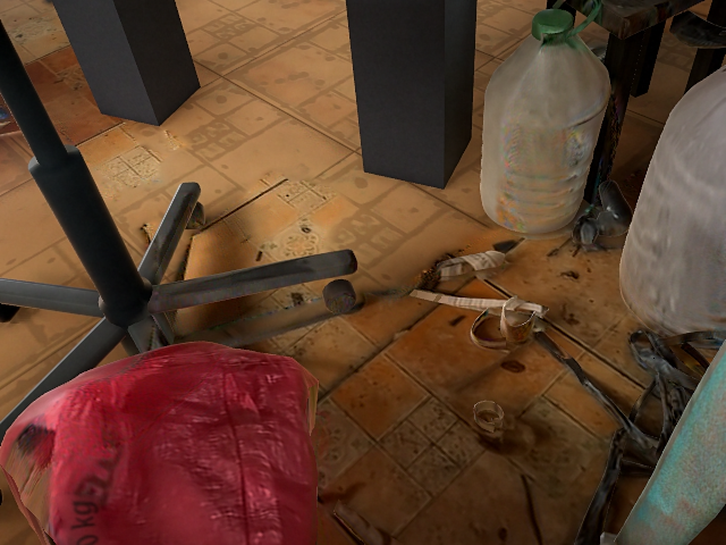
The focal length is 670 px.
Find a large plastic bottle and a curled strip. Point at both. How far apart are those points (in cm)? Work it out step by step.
Large plastic bottle: pixel (537, 142), depth ≈ 83.3 cm
Curled strip: pixel (507, 329), depth ≈ 83.7 cm
Offset across the image ≈ 23.7 cm
Depth offset = 83.7 − 83.3 = 0.4 cm
Total distance = √(offset across the image² + depth offset²) = √(23.7² + 0.4²) = 23.7 cm
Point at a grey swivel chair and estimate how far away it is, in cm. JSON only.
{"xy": [133, 296], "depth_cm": 76.6}
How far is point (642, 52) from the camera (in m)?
1.125
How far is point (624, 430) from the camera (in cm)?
74.8
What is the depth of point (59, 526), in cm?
49.9
